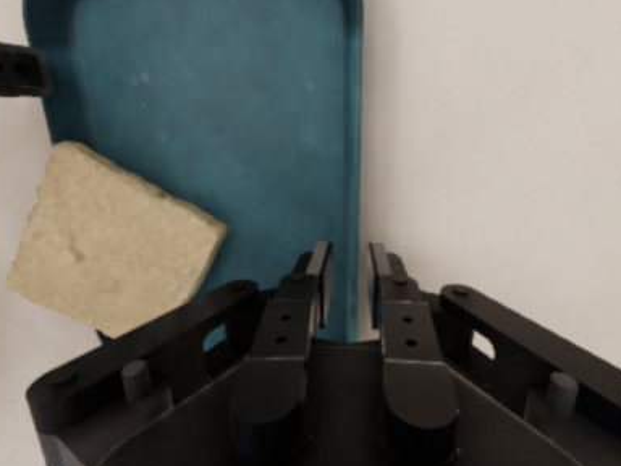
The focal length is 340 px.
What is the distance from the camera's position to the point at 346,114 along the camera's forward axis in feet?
0.52

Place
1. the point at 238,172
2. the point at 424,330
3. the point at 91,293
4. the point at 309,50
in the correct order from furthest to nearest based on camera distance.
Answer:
the point at 91,293 → the point at 238,172 → the point at 309,50 → the point at 424,330

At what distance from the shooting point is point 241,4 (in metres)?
0.16

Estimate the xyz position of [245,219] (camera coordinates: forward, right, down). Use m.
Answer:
(0.196, -0.035, -0.008)

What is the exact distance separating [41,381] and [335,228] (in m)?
0.13

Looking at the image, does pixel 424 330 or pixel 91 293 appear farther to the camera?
pixel 91 293

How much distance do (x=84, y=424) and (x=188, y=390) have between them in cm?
2.5

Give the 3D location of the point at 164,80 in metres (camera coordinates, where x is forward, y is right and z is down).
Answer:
(0.184, -0.075, -0.080)

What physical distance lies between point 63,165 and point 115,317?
88 millimetres

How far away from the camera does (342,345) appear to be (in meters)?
0.09

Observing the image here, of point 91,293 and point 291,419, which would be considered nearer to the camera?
point 291,419

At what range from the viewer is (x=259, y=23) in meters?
0.16

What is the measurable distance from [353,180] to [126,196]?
119 mm

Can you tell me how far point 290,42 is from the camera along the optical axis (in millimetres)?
157

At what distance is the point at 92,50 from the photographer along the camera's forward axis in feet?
0.63

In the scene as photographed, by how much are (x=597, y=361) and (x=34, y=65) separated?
23.7 centimetres

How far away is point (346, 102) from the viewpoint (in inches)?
6.18

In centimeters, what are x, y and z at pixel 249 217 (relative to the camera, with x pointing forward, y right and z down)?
(19.5, -3.2, -0.9)

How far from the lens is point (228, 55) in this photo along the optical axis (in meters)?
0.17

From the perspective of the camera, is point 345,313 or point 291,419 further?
point 345,313

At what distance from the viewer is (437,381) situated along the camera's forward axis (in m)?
0.06

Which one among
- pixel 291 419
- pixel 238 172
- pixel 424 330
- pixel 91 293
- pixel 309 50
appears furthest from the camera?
pixel 91 293

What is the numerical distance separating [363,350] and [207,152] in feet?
0.47
